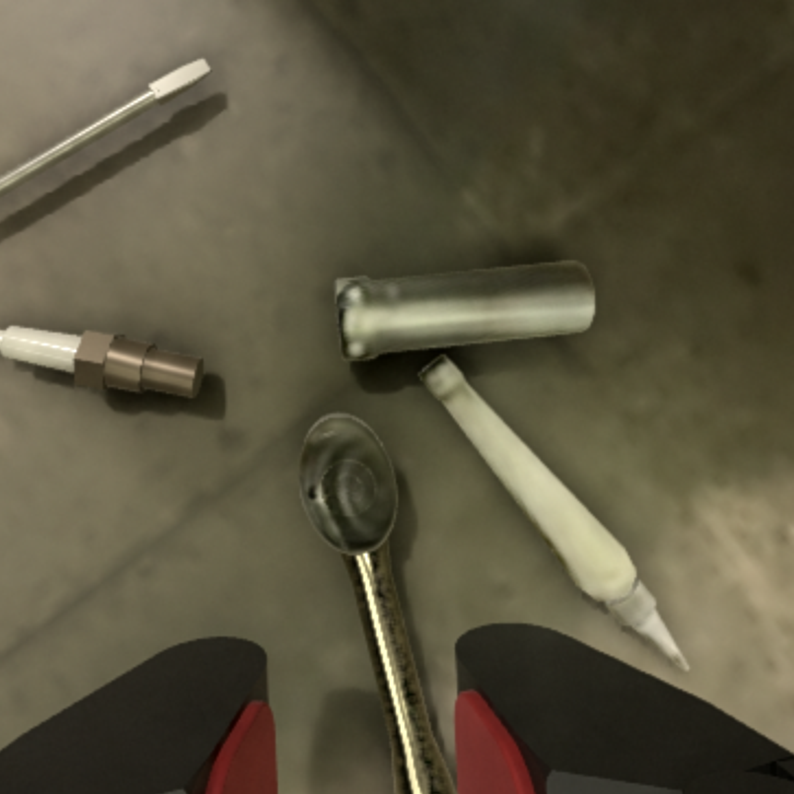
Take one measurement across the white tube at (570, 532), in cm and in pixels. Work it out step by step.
Actual size ≈ 12.3 cm
Edge pixels: (426, 367), (688, 667)
Size in the image = √((688 - 426)² + (667 - 367)²) = 398 px
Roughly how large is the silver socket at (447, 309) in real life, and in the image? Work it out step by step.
Actual size ≈ 7.7 cm
Edge pixels: (337, 320), (594, 295)
Size in the image = √((594 - 337)² + (320 - 295)²) = 258 px
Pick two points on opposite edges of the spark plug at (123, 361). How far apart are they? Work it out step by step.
Actual size ≈ 6.3 cm
Edge pixels: (0, 350), (203, 369)
Size in the image = √((203 - 0)² + (369 - 350)²) = 204 px
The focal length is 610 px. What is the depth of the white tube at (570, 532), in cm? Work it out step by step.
Depth = focal length × actual size / size in the image = 610 × 12.3 / 398 = 18.9 cm
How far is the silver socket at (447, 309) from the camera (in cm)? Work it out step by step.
Depth = focal length × actual size / size in the image = 610 × 7.7 / 258 = 18.2 cm
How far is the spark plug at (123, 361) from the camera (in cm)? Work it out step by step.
Depth = focal length × actual size / size in the image = 610 × 6.3 / 204 = 18.8 cm
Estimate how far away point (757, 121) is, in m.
0.211
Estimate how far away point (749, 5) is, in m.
0.213
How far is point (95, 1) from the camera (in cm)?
21.2
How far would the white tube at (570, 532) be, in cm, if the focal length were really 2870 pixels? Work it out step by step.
Depth = focal length × actual size / size in the image = 2870 × 12.3 / 398 = 88.7 cm
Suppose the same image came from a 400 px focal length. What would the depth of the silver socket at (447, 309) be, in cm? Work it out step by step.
Depth = focal length × actual size / size in the image = 400 × 7.7 / 258 = 11.9 cm
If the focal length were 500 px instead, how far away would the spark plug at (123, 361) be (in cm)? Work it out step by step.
Depth = focal length × actual size / size in the image = 500 × 6.3 / 204 = 15.4 cm
